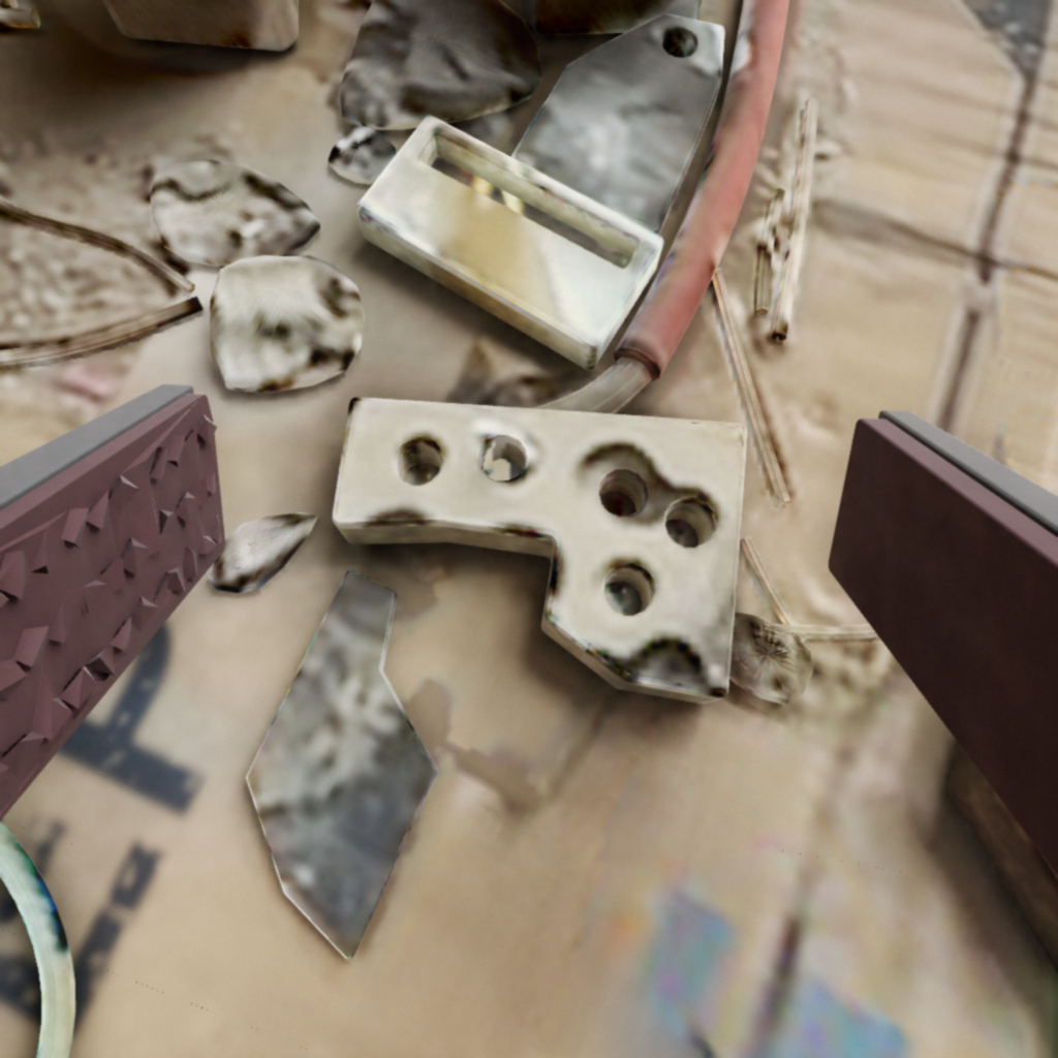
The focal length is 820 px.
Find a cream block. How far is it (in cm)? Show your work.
Pixel: (628, 514)
Endpoints: (343, 535), (737, 564)
Apparent size = sqrt((737 - 343)^2 + (564 - 535)^2) = 395 px
True size ≈ 5.3 cm
Distance = focal length * true size / apparent size = 820 * 5.3 / 395 = 11.0 cm
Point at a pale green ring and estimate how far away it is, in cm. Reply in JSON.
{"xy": [53, 1015], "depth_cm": 9.8}
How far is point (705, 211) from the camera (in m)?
0.126
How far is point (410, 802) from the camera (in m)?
0.107
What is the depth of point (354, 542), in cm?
11.7
